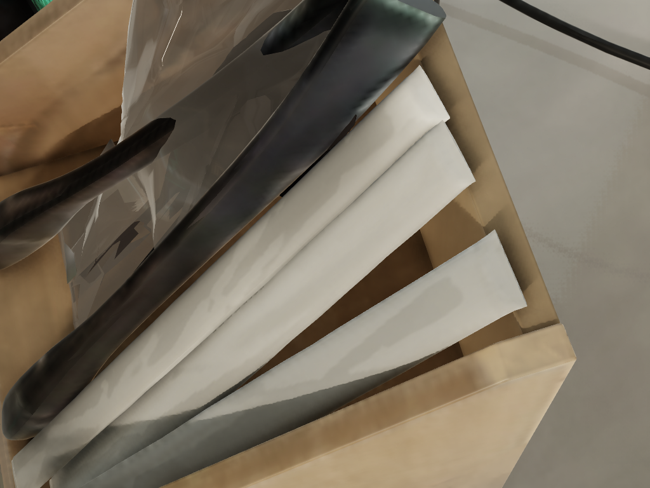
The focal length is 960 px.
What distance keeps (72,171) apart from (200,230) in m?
0.072

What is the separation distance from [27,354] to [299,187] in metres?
0.157

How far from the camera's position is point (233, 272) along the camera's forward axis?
26.7 centimetres

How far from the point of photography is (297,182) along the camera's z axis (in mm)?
265

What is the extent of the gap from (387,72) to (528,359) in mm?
76

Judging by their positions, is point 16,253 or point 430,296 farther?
point 16,253

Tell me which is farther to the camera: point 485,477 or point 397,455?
point 485,477

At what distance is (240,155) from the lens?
0.819 ft

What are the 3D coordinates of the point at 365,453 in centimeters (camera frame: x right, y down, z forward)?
(1.0, 5.2, 24.0)

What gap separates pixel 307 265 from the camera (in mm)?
250

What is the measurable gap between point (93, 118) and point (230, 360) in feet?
0.460

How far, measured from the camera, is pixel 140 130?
28.8 cm

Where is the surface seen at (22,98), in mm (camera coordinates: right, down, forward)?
(-107, -51, 342)

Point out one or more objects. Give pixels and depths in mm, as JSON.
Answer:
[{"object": "wrapped chopsticks", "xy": [238, 279], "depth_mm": 266}]

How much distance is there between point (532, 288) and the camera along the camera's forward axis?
214mm

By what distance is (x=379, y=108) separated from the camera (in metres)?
0.237

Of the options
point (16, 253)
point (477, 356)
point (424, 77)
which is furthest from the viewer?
point (16, 253)

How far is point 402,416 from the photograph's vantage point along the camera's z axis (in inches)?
8.55
